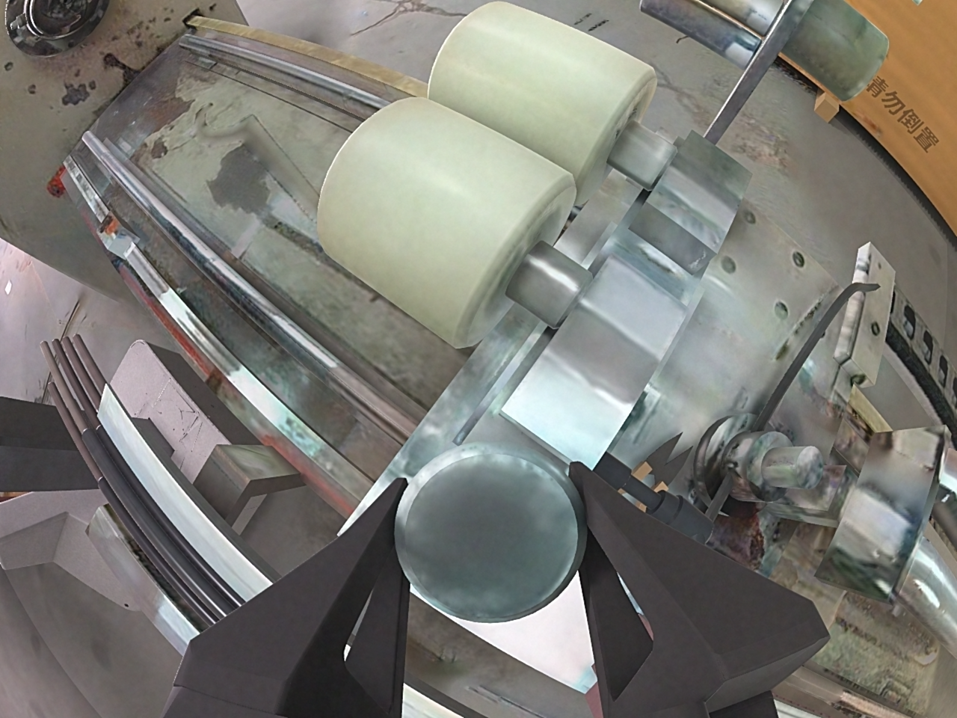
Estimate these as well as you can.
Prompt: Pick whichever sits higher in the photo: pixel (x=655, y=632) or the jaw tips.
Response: the jaw tips

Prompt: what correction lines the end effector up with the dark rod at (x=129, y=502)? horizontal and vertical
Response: left by 26.6 centimeters and down by 11.5 centimeters

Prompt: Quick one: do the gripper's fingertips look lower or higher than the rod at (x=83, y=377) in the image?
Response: lower

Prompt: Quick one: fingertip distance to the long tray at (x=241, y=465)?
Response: around 24.1 centimeters

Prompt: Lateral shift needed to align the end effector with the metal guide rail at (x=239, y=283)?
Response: left by 21.1 centimeters

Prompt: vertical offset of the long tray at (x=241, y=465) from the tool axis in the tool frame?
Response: down by 10.9 centimeters

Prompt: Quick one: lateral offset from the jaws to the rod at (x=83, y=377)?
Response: left by 36.0 centimeters

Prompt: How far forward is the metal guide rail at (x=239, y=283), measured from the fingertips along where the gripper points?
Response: around 23.8 centimeters

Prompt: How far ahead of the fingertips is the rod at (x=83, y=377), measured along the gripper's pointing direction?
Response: around 14.4 centimeters

